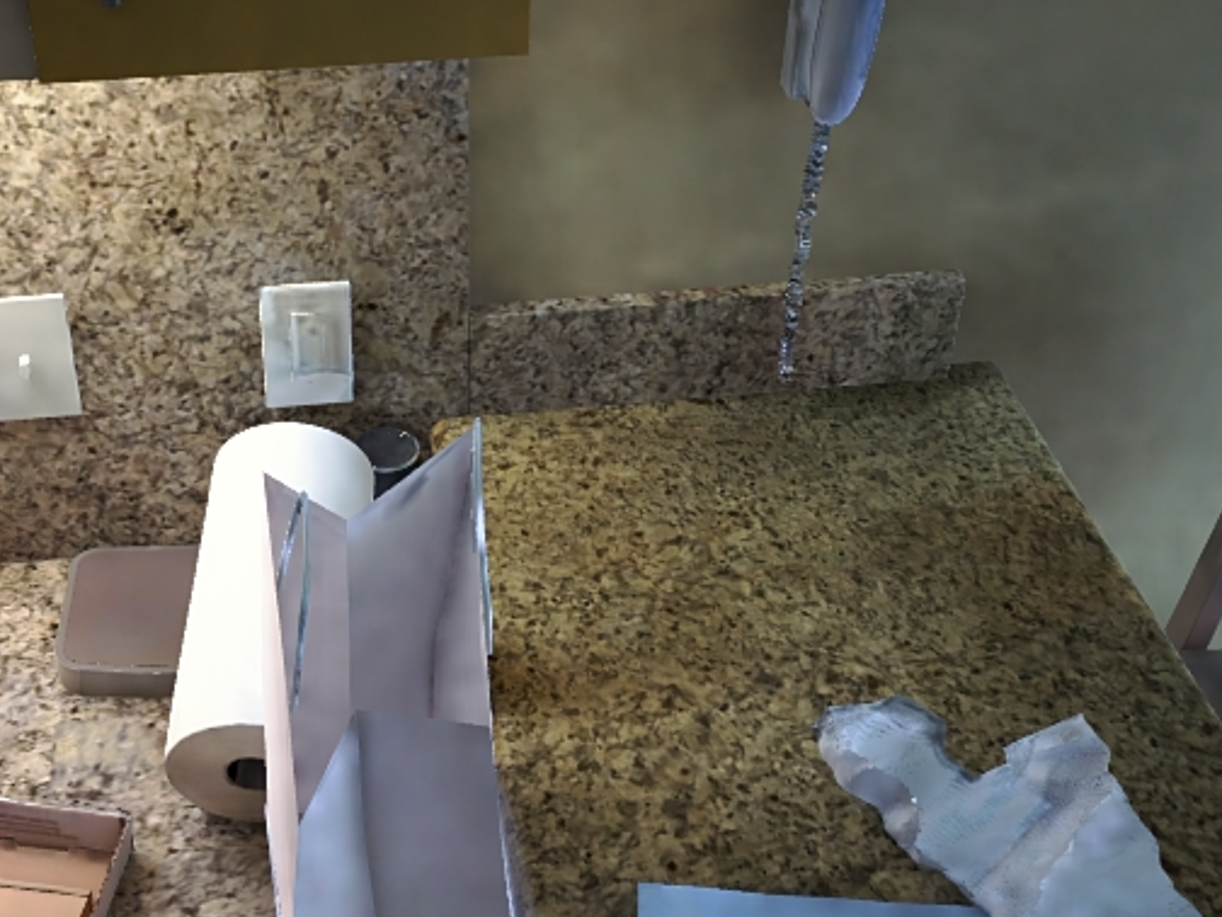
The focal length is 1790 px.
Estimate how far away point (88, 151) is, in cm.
133.1
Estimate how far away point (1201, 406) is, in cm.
164.2
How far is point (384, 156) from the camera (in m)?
1.36
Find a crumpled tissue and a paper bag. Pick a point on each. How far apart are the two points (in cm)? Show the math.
Crumpled tissue: at (1080, 850), depth ≈ 106.6 cm
Paper bag: at (333, 658), depth ≈ 107.4 cm
Difference across the image ≈ 45.9 cm
Depth difference = 107.4 − 106.6 = 0.8 cm
Straight-line distance = √(difference across the image² + depth difference²) = √(45.9² + 0.8²) = 45.9 cm
